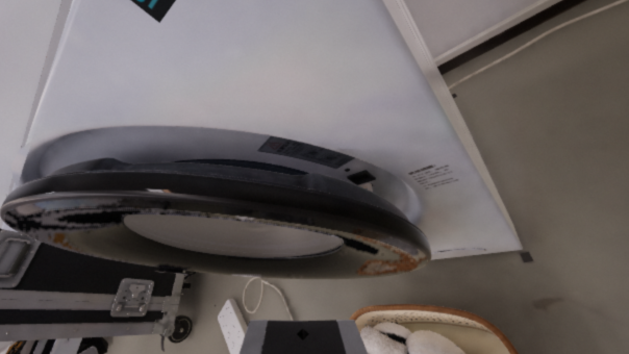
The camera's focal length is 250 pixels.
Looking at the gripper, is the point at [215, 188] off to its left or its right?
Left.
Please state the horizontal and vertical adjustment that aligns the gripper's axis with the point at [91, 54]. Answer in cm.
Left by 10.2cm, then up by 10.5cm.
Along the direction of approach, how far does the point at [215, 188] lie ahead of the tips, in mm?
71mm.
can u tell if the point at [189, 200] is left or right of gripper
Left.
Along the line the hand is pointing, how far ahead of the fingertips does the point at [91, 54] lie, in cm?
4.5cm.
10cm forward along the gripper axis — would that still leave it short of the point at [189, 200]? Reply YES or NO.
NO.
